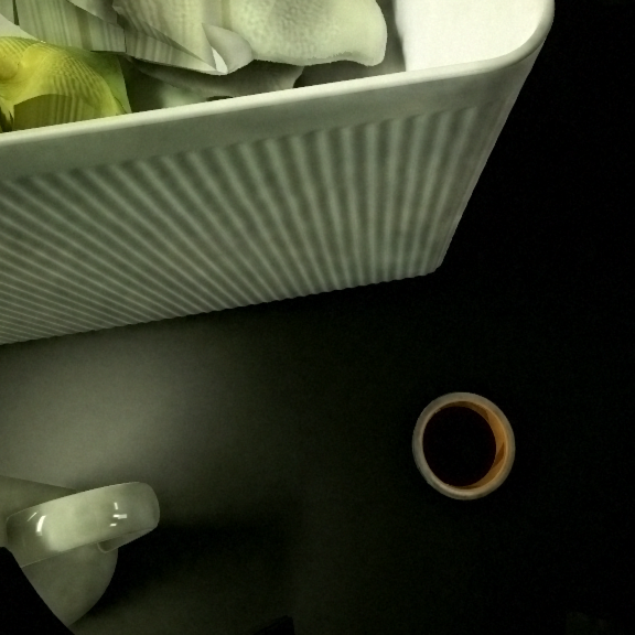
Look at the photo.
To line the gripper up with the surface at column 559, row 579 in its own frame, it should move 6.3 cm right and 6.2 cm down.
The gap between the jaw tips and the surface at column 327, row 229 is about 13.5 cm.
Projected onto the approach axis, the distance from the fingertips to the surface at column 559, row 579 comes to 7.7 cm.
